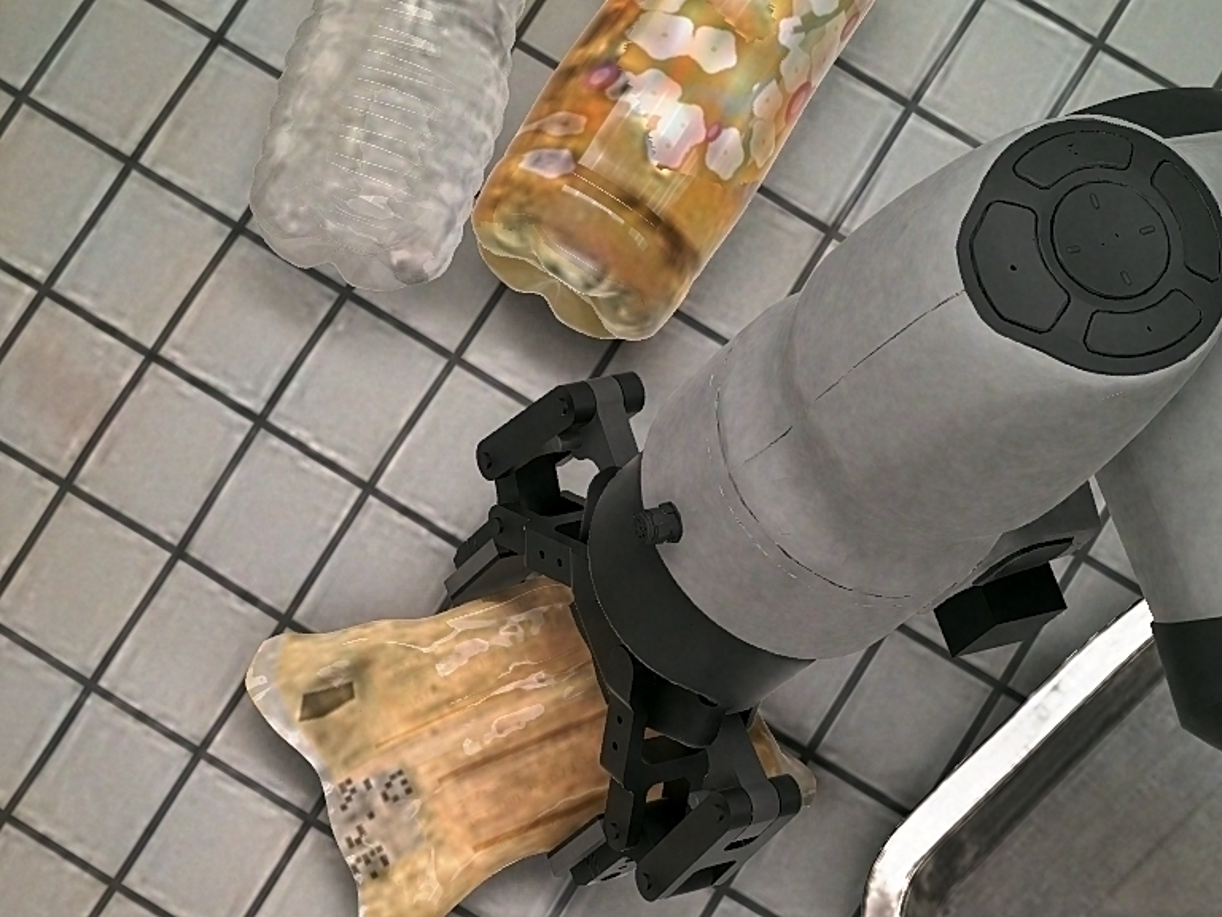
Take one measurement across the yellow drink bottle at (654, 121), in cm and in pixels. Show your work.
Physical size ≈ 6.9 cm
Endpoints: (560, 63), (758, 186)
Size in the image = sqrt((758 - 560)^2 + (186 - 63)^2) = 233 px
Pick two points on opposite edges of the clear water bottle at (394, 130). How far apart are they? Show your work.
Physical size ≈ 6.6 cm
Endpoints: (275, 98), (491, 157)
Size in the image = sqrt((491 - 275)^2 + (157 - 98)^2) = 224 px
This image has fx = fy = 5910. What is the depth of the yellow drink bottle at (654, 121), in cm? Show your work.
Depth = focal length * physical size / size in the image = 5910 * 6.9 / 233 = 175.0 cm
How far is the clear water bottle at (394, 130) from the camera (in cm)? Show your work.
Depth = focal length * physical size / size in the image = 5910 * 6.6 / 224 = 174.1 cm
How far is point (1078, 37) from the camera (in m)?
1.809
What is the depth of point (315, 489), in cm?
176.4
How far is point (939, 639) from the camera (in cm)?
175.7
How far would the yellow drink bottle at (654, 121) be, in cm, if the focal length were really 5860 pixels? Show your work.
Depth = focal length * physical size / size in the image = 5860 * 6.9 / 233 = 173.5 cm
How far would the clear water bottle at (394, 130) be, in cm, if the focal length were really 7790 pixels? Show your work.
Depth = focal length * physical size / size in the image = 7790 * 6.6 / 224 = 229.5 cm
